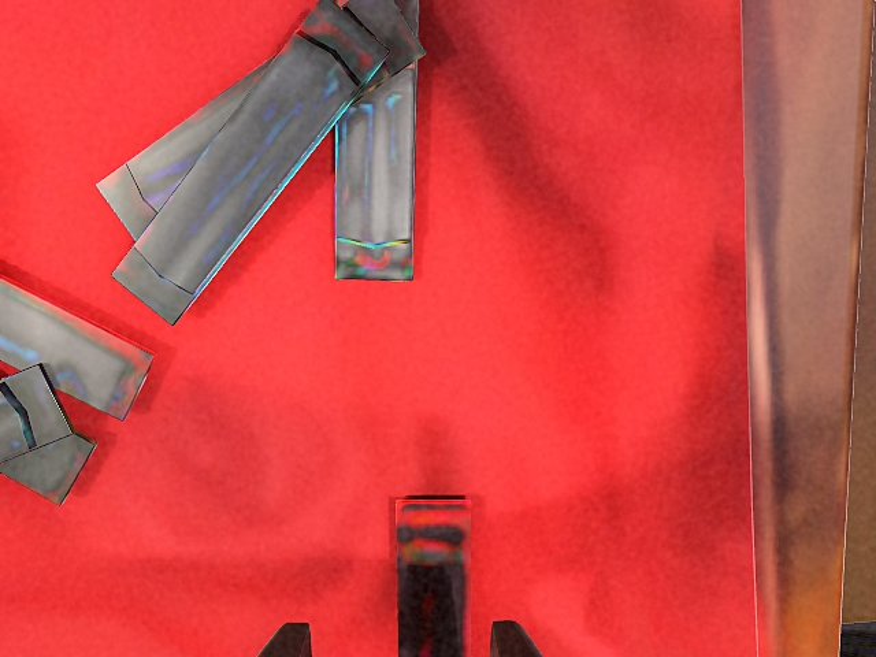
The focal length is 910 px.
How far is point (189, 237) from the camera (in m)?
0.111
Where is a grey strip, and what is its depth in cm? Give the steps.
Pixel: (308, 100)
Endpoints: (140, 299), (358, 22)
Size in pixels = √((358 − 140)² + (299 − 22)²) = 352 px
Real size ≈ 4.3 cm
Distance from the camera = focal length × real size / size in pixels = 910 × 4.3 / 352 = 11.1 cm
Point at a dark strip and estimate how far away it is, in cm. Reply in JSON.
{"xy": [437, 627], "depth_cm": 12.3}
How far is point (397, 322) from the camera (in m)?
0.118
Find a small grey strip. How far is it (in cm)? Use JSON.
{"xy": [114, 370], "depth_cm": 11.6}
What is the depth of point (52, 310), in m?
0.115
